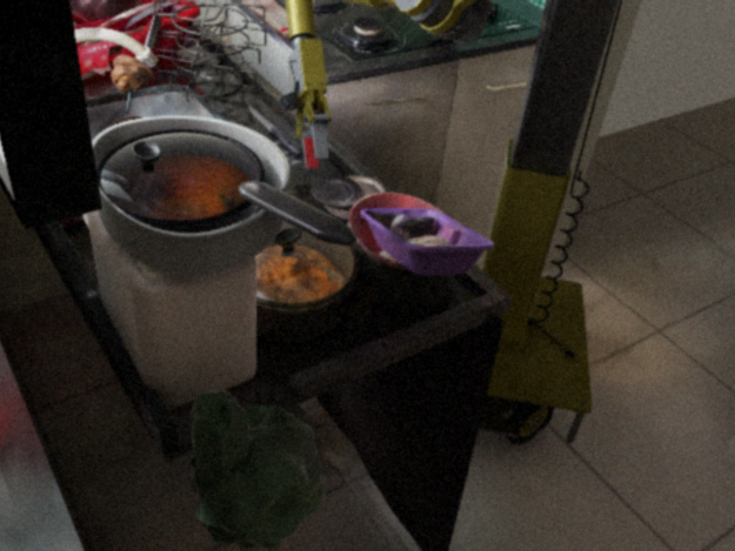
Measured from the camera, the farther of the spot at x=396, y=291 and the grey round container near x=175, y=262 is the spot at x=396, y=291.
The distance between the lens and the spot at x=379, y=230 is 3.7 ft.
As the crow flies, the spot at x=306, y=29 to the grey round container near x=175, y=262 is 2.2 ft.
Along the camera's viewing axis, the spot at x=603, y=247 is 9.5 ft out.
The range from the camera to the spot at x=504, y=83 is 7.1 ft.
